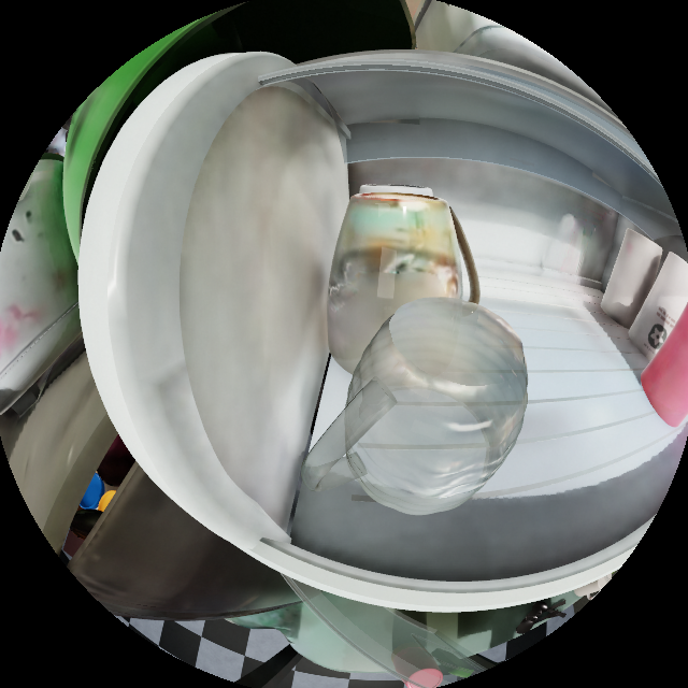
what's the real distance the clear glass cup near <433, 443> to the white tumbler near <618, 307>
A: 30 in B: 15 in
B
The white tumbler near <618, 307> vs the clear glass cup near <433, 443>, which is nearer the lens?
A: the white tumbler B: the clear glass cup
B
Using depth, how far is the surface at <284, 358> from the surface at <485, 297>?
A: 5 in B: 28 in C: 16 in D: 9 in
D
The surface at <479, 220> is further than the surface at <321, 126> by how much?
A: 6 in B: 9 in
A
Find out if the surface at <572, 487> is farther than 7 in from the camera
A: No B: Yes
A
